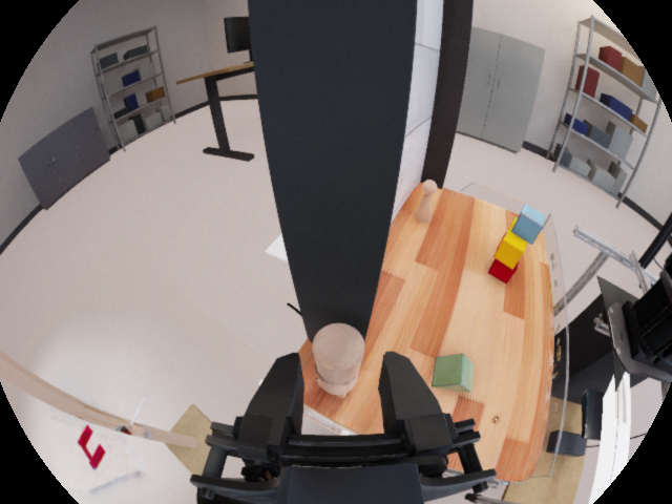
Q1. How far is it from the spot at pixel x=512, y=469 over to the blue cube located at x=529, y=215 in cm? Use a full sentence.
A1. The 3D distance between the spot at pixel x=512, y=469 and the blue cube located at x=529, y=215 comes to 25.1 centimeters.

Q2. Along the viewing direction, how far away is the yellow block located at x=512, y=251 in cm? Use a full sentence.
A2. From the look of it, the yellow block located at x=512, y=251 is 22.0 centimeters from the camera.

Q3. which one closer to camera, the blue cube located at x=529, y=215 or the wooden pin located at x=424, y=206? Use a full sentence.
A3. Between the blue cube located at x=529, y=215 and the wooden pin located at x=424, y=206, the one that comes first in depth is the blue cube.

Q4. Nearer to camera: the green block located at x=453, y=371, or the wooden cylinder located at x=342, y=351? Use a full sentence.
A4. Of the green block located at x=453, y=371 and the wooden cylinder located at x=342, y=351, the one in front from the camera's view is the wooden cylinder.

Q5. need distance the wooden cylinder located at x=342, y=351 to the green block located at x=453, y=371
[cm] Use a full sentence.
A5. The wooden cylinder located at x=342, y=351 and the green block located at x=453, y=371 are 11.8 centimeters apart.

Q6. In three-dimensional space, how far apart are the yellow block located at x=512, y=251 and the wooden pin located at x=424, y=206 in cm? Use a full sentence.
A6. Measured in 3D, the distance from the yellow block located at x=512, y=251 to the wooden pin located at x=424, y=206 is 13.5 centimeters.

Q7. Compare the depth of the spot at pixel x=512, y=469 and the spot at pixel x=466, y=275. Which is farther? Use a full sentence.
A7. Depth comparison of the spot at pixel x=512, y=469 and the spot at pixel x=466, y=275: the farther is the spot at pixel x=466, y=275.

